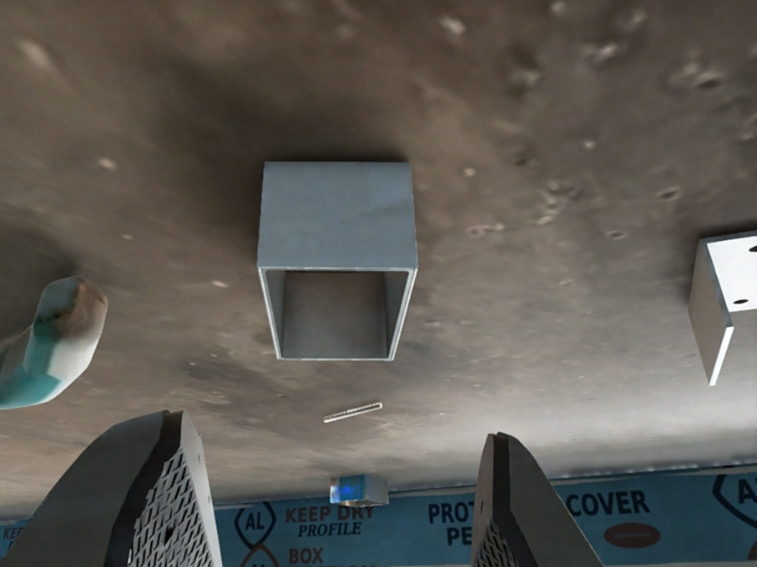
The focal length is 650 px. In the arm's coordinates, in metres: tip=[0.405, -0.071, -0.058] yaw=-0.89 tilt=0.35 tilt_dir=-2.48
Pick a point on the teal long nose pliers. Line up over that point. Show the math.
Teal long nose pliers: at (49, 349)
Spot straight below the gripper: (342, 232)
Gap right in the image ≈ -0.061 m
Gap up in the image ≈ -0.017 m
Image right, in the arm's axes = (cos(yaw), sin(yaw)) = (cos(-0.89), sin(-0.89)) = (0.629, -0.777)
Image up, in the arm's axes = (-sin(yaw), cos(yaw)) = (0.777, 0.629)
Move = gap right × image right + gap up × image up = -0.061 × (0.629, -0.777) + (-0.017) × (0.777, 0.629) = (-0.052, 0.037) m
New position = tip + move = (0.405, -0.071) + (-0.052, 0.037) = (0.353, -0.034) m
Length of the move = √((-0.052)² + 0.037²) = 0.064 m
Lined up already (within 0.02 m)? 0.064 ≥ 0.02, so no
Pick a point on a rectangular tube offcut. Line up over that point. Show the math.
Rectangular tube offcut: at (305, 315)
Spot straight below the gripper: (342, 232)
Gap right in the image ≈ -0.008 m
Gap up in the image ≈ -0.018 m
Image right, in the arm's axes = (cos(yaw), sin(yaw)) = (cos(-0.89), sin(-0.89)) = (0.629, -0.777)
Image up, in the arm's axes = (-sin(yaw), cos(yaw)) = (0.777, 0.629)
Move = gap right × image right + gap up × image up = -0.008 × (0.629, -0.777) + (-0.018) × (0.777, 0.629) = (-0.019, -0.005) m
New position = tip + move = (0.405, -0.071) + (-0.019, -0.005) = (0.386, -0.076) m
Length of the move = √((-0.019)² + (-0.005)²) = 0.01965 m
Lined up already (within 0.02 m)? 0.01965 < 0.02, so yes
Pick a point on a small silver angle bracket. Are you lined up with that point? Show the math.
Small silver angle bracket: at (733, 255)
Spot straight below the gripper: (342, 232)
Gap right in the image ≈ 0.081 m
Gap up in the image ≈ -0.004 m
Image right, in the arm's axes = (cos(yaw), sin(yaw)) = (cos(-0.89), sin(-0.89)) = (0.629, -0.777)
Image up, in the arm's axes = (-sin(yaw), cos(yaw)) = (0.777, 0.629)
Move = gap right × image right + gap up × image up = 0.081 × (0.629, -0.777) + (-0.004) × (0.777, 0.629) = (0.048, -0.065) m
New position = tip + move = (0.405, -0.071) + (0.048, -0.065) = (0.453, -0.136) m
Length of the move = √(0.048² + (-0.065)²) = 0.081 m
Lined up (within 0.02 m)? 0.081 ≥ 0.02, so no
